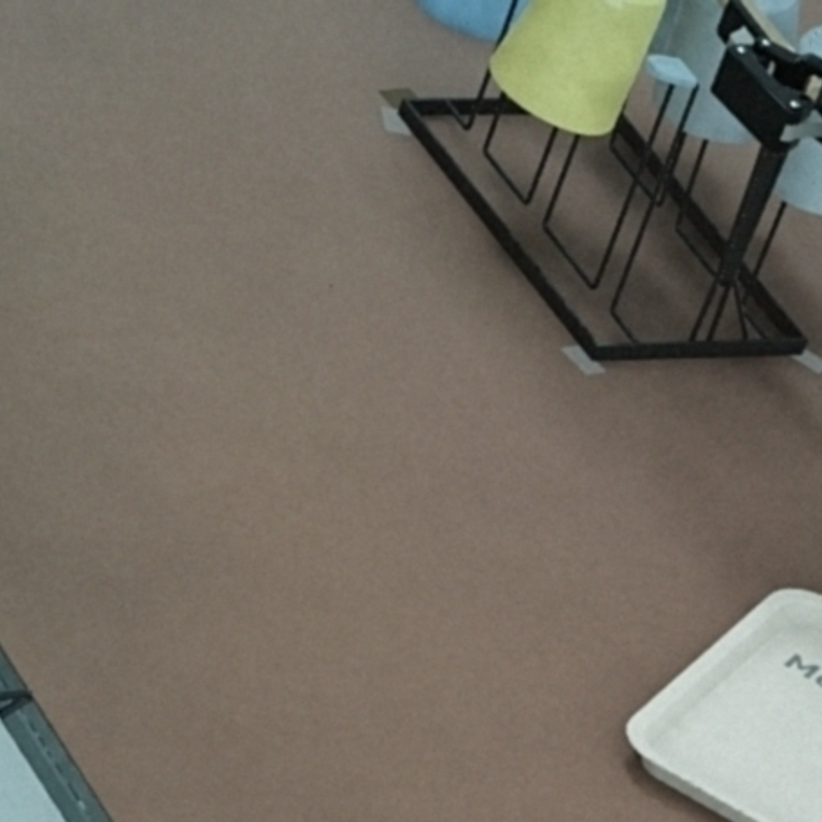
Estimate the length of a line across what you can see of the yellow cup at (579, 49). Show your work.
Physical size: about 6.9 cm
Opposite edges: (516, 21), (635, 74)
Apparent size = sqrt((635 - 516)^2 + (74 - 21)^2) = 130 px
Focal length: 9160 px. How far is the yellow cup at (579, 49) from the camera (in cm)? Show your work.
Depth = focal length * physical size / apparent size = 9160 * 6.9 / 130 = 486.2 cm
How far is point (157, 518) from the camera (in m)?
4.525
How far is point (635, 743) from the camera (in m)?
4.465
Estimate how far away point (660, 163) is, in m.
4.957
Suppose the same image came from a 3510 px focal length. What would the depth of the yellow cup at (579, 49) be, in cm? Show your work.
Depth = focal length * physical size / apparent size = 3510 * 6.9 / 130 = 186.3 cm
